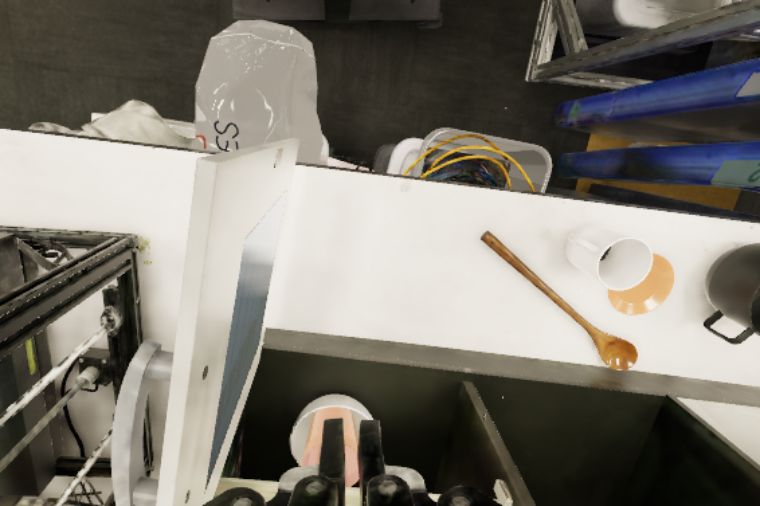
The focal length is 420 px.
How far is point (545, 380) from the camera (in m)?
0.586
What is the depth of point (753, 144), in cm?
72.6
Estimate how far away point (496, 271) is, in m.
0.614
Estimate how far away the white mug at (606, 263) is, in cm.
53.9
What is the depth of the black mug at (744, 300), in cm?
59.5
